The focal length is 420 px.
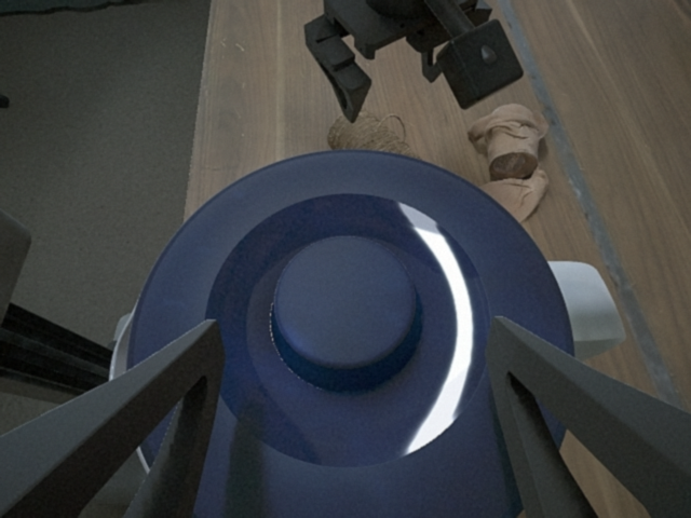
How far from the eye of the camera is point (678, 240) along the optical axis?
0.458m

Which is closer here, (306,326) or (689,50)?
(306,326)

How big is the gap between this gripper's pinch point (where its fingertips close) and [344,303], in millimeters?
18

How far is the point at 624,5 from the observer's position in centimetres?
63.9

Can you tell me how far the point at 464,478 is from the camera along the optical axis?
0.121 meters

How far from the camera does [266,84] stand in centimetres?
59.0

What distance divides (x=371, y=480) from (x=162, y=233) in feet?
5.073

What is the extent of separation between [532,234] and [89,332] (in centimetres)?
138.4

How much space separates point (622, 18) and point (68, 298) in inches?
64.13

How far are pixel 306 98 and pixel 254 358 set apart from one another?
503 millimetres

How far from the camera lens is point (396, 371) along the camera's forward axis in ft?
0.450

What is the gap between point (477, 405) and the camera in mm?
128

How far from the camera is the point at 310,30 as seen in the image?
0.319 meters

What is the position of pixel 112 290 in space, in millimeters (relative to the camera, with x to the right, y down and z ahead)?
(-784, 107, 1413)

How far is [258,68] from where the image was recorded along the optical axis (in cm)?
60.6

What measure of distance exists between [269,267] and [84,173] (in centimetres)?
182.3

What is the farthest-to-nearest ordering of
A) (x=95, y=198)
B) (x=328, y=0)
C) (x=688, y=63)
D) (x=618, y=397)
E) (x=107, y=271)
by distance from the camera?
1. (x=95, y=198)
2. (x=107, y=271)
3. (x=688, y=63)
4. (x=328, y=0)
5. (x=618, y=397)

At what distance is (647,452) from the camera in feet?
0.185

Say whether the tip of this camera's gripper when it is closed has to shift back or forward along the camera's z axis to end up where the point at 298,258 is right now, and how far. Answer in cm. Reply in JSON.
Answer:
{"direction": "forward", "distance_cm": 2.5}

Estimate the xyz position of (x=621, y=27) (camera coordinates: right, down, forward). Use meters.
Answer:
(0.406, -0.341, 0.617)

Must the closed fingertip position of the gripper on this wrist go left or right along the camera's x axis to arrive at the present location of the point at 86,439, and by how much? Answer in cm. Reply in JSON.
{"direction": "left", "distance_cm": 3.9}

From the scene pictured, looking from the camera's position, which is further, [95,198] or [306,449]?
[95,198]

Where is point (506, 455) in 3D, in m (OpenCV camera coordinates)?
(0.048, 0.058, 0.124)

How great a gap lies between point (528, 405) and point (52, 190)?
1937mm

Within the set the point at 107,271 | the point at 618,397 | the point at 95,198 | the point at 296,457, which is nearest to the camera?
the point at 618,397

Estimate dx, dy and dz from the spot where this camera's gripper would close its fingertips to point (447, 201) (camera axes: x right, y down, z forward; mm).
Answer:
(37, -44, 49)

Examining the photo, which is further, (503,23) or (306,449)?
(503,23)
